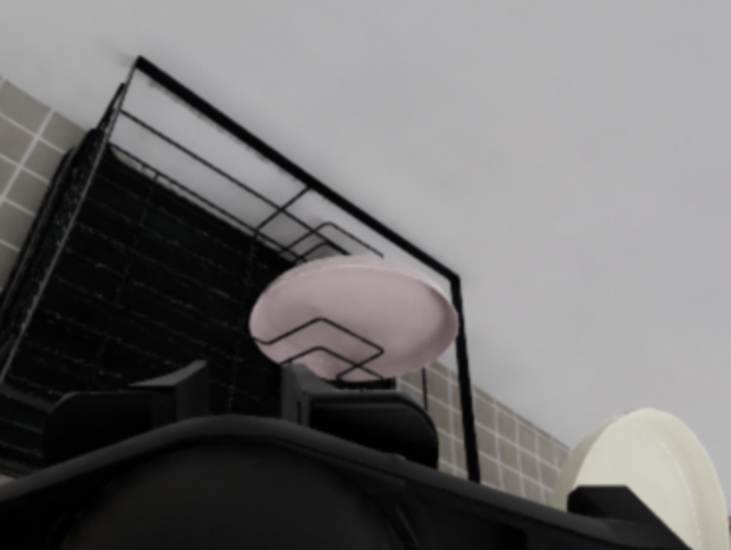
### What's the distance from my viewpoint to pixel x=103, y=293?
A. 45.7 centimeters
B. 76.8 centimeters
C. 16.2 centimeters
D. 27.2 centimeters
A. 45.7 centimeters

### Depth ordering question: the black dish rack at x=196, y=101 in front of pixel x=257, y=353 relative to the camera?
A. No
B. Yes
B. Yes

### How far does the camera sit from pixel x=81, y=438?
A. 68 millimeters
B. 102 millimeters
B. 102 millimeters

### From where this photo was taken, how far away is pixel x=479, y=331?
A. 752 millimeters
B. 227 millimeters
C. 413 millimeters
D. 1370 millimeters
A. 752 millimeters

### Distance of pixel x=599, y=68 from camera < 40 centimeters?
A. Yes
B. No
B. No

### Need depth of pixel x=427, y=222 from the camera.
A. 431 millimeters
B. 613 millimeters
B. 613 millimeters

